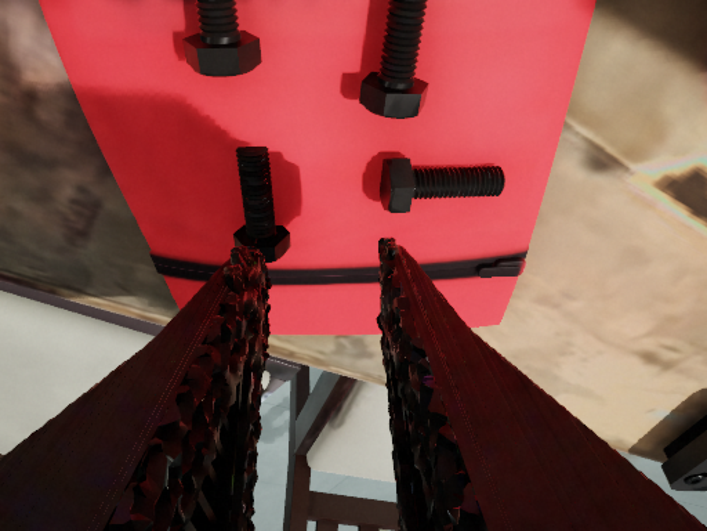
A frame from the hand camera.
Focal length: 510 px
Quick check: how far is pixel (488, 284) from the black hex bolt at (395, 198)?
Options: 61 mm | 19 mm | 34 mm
61 mm
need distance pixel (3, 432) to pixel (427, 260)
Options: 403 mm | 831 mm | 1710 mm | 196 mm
831 mm
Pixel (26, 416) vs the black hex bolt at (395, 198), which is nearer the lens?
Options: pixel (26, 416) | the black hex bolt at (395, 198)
the black hex bolt at (395, 198)
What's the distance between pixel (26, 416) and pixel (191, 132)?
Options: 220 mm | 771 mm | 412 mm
771 mm
